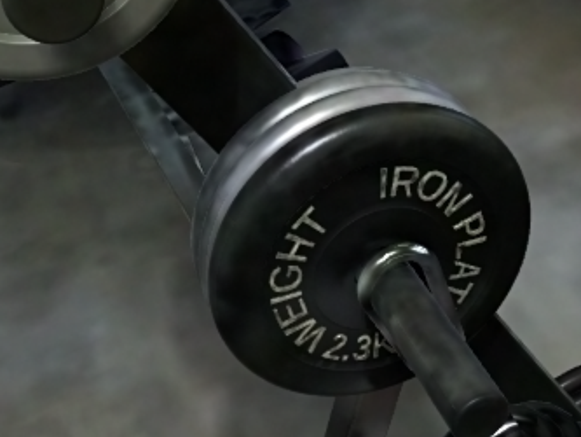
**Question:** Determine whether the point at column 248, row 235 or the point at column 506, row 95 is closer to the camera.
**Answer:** the point at column 248, row 235

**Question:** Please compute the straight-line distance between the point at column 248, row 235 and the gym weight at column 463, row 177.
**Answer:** 10.5 cm

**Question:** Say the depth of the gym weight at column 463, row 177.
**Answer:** 46.2 cm

